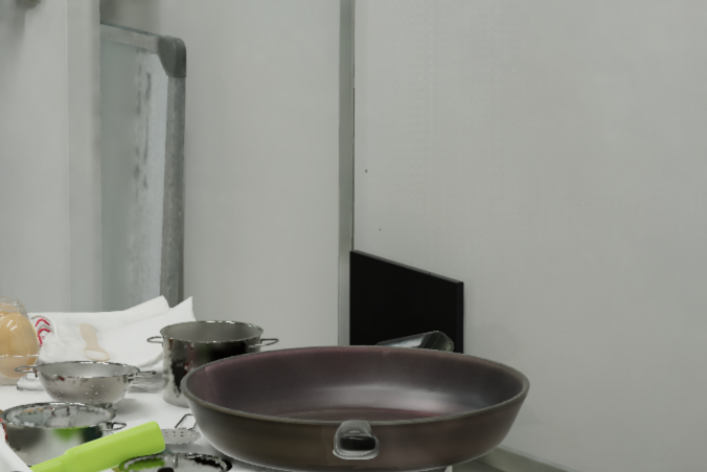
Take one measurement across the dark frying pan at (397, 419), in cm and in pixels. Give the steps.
Physical size ~ 29.0 cm
Edge pixels: (191, 410), (519, 410)
Size in pixels = 519 - 191 = 328 px
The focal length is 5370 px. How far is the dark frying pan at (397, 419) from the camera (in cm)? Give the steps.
Distance = focal length * physical size / size in pixels = 5370 * 29.0 / 328 = 474.8 cm
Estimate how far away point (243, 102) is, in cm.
590.2
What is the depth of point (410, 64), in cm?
559.2
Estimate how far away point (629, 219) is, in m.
5.288
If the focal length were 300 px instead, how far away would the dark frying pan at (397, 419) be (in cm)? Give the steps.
Distance = focal length * physical size / size in pixels = 300 * 29.0 / 328 = 26.5 cm
